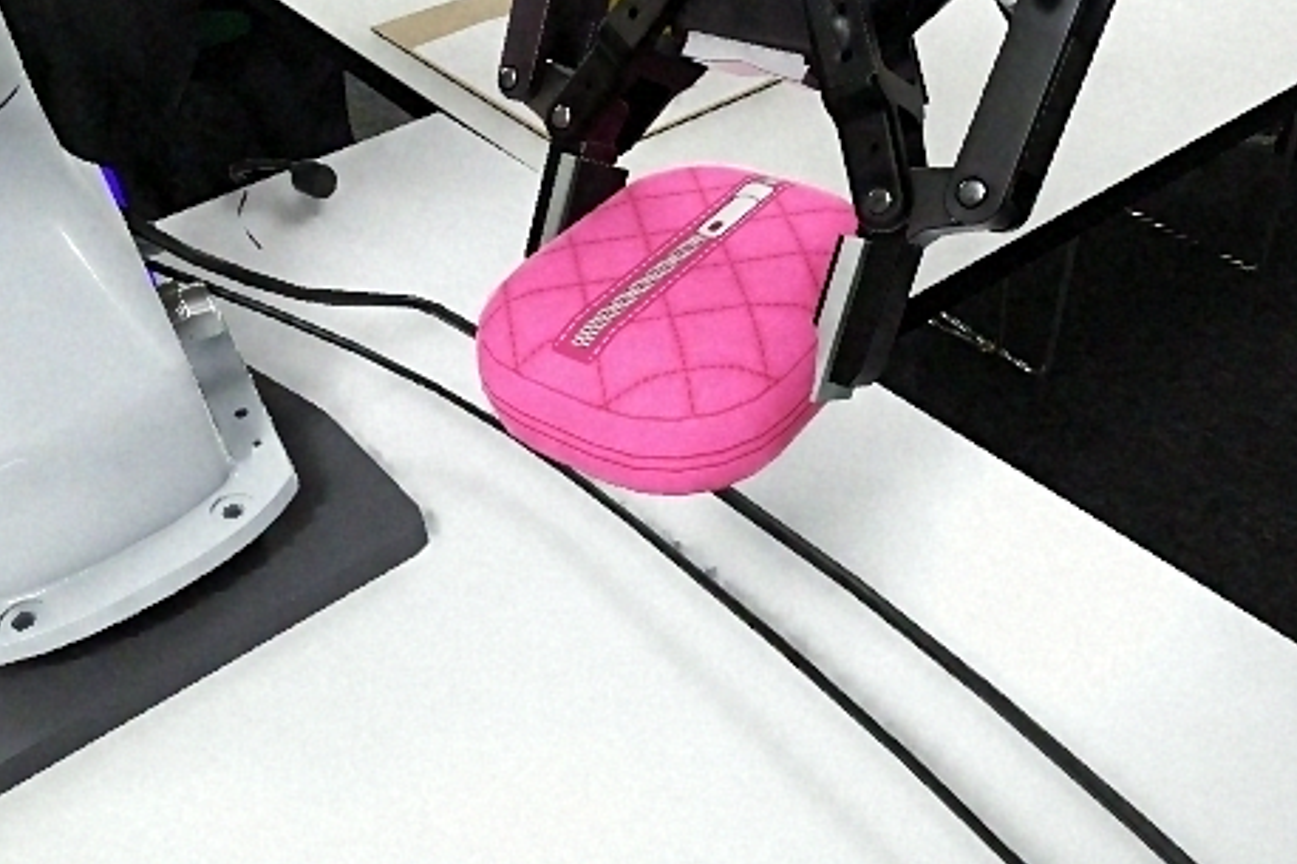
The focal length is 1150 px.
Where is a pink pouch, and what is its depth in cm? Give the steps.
Location: (621, 310)
Endpoints: (490, 292), (818, 353)
Size in pixels = sqrt((818 - 490)**2 + (353 - 292)**2) = 334 px
Real size ~ 7.5 cm
Distance from the camera = focal length * real size / size in pixels = 1150 * 7.5 / 334 = 25.8 cm
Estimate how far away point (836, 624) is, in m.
0.441
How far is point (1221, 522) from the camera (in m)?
1.477
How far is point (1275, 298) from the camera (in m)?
1.818
